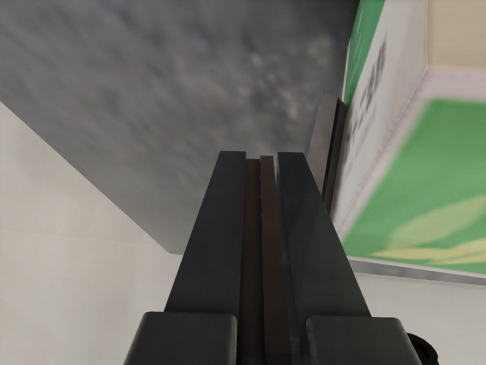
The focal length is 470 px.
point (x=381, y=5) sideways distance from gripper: Right: 25 mm.
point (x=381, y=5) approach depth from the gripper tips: 34 mm.
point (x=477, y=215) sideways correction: Right: 42 mm.
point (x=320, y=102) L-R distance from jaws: Right: 16 mm.
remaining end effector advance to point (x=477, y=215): 11 mm.
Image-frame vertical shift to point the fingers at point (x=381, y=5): Up.
